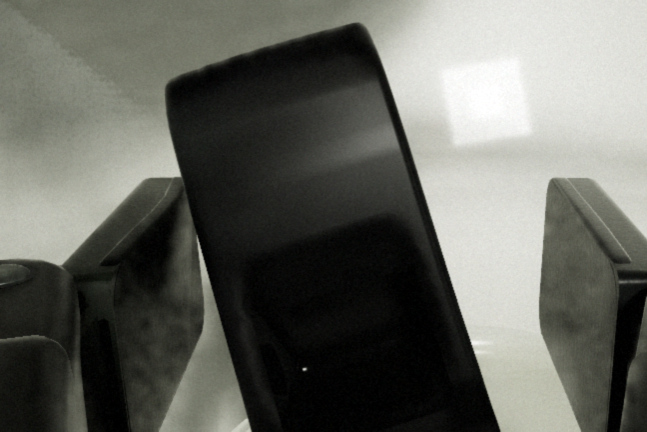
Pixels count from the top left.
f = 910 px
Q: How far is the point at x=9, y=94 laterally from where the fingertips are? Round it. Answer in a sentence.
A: The horizontal offset in the image from the tool tip to the point at x=9, y=94 is 8 centimetres left.
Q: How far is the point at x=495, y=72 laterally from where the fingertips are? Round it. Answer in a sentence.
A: The horizontal offset in the image from the tool tip to the point at x=495, y=72 is 3 centimetres right.
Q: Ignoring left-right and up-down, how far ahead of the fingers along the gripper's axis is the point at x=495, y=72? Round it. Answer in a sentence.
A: Along where the gripper points, the separation between its tips and the point at x=495, y=72 is 9 centimetres.
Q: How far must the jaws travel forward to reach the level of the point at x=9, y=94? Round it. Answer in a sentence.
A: Along the gripper's pointing direction, the point at x=9, y=94 lies ahead of the fingertips by 9 centimetres.
